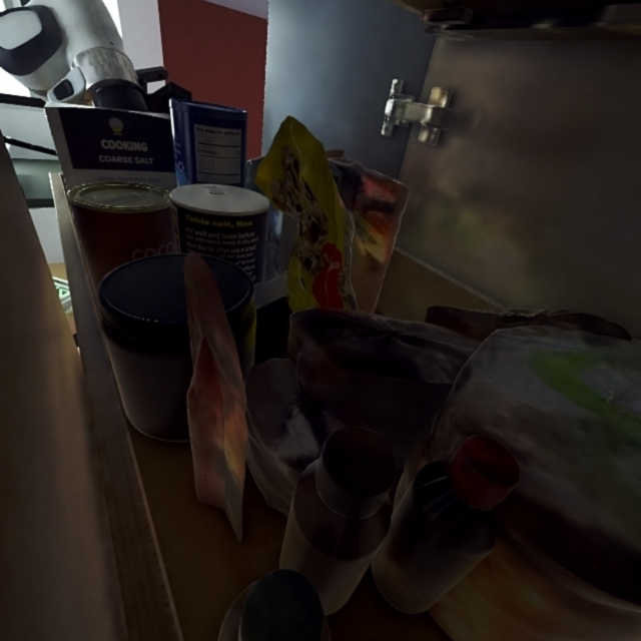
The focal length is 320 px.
**Identify the one closer to the camera: the red packet at pixel [226, 451] or the small dark bottle at pixel [341, 534]. Answer in JSON.**
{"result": "small dark bottle"}

**Find the distance between the red packet at pixel [226, 451] and the yellow bag at pixel [301, 163]. Measure in metres. Answer in JSON.**
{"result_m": 0.190}

**what is distance between the food bag at pixel [478, 325] and the small dark bottle at pixel [341, 534]
Measure in metres. Answer in JSON.**
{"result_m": 0.177}

**Between the spot at pixel [378, 525] and the spot at pixel [460, 331], what's closest to the camera? Answer in JSON.**
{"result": "spot at pixel [378, 525]"}

**Need to know if the yellow bag at pixel [301, 163] is further from the camera than the spot at pixel [366, 225]. Answer in JSON.**
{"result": false}

**In terms of depth, which comes first from the camera: the spot at pixel [180, 121] or the food bag at pixel [478, 325]? Answer in JSON.**
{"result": "food bag at pixel [478, 325]"}

**How long would a straight line from the spot at pixel [368, 443] to the spot at pixel [620, 415] be in metres? Answer in JSON.**
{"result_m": 0.137}

